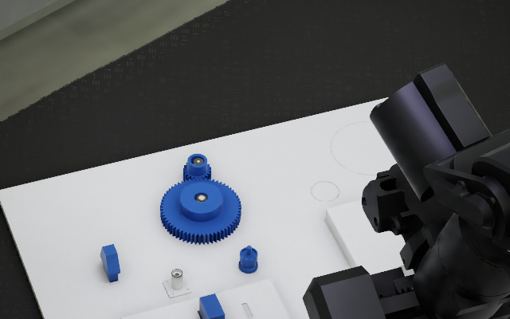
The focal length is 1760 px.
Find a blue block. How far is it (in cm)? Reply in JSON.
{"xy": [111, 271], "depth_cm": 129.9}
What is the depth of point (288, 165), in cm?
140.2
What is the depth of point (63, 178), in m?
1.384
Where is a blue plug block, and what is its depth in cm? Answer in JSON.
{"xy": [209, 306], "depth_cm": 126.3}
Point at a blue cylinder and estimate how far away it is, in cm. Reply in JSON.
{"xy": [246, 263], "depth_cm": 131.2}
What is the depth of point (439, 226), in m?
1.079
